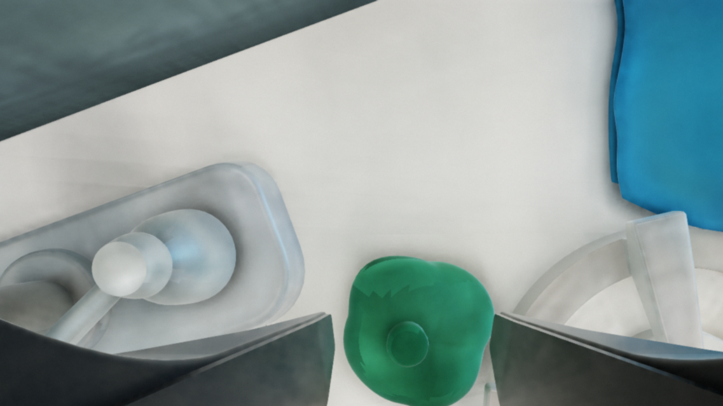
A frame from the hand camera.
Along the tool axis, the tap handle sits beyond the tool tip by 14 millimeters.
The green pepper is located 41 millimeters from the end effector's fingertips.
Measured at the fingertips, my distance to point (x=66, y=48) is 160 millimeters.
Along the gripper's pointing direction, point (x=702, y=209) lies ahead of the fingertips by 61 millimeters.
